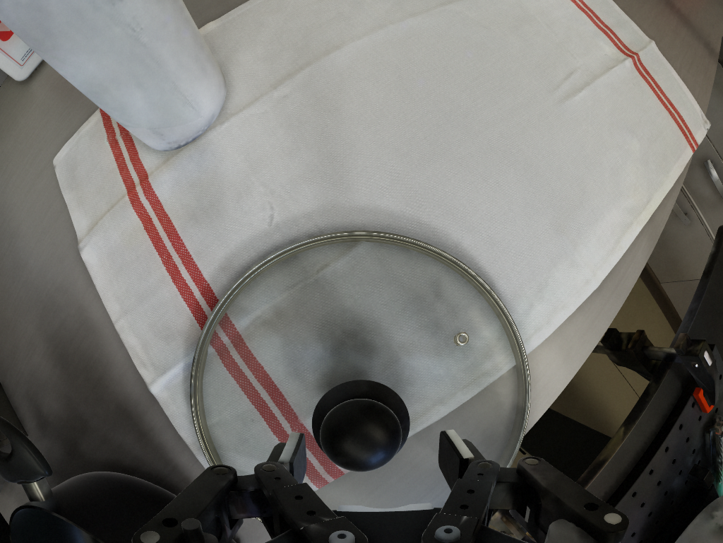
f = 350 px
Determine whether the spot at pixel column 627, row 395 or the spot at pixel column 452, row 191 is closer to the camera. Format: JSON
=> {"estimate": "spot at pixel column 452, row 191"}
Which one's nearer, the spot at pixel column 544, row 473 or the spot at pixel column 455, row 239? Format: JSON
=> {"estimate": "spot at pixel column 544, row 473"}
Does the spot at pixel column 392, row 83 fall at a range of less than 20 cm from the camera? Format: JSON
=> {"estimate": false}
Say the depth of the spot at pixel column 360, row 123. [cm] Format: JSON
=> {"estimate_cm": 24.8}
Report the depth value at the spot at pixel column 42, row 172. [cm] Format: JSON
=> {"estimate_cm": 24.9}
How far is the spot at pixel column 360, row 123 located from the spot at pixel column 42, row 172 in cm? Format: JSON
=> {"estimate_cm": 34.6}
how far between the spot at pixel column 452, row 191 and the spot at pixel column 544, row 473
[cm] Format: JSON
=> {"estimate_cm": 19.6}
